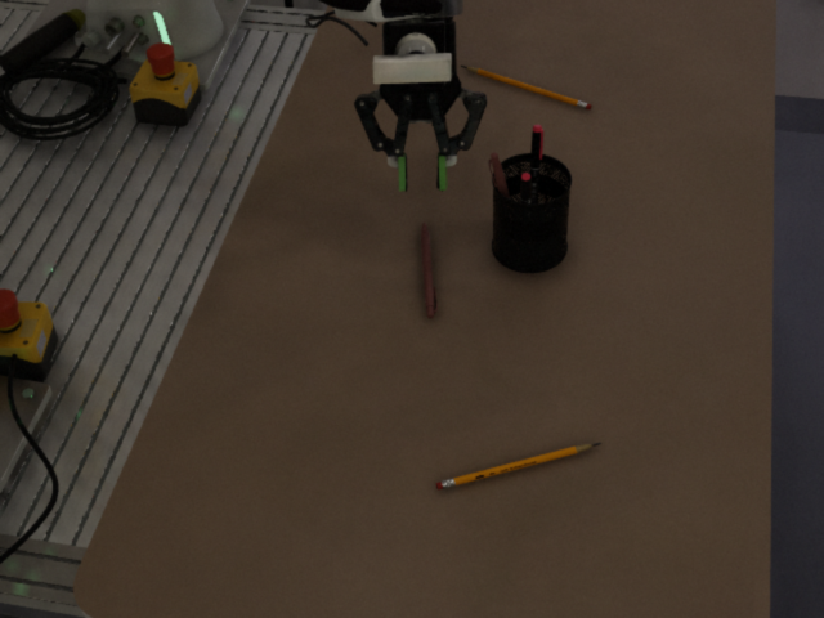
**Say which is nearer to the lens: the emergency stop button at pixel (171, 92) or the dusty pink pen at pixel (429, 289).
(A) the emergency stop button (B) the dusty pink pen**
B

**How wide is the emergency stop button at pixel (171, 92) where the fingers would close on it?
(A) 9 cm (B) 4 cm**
A

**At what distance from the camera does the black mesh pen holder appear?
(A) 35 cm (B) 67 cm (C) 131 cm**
C

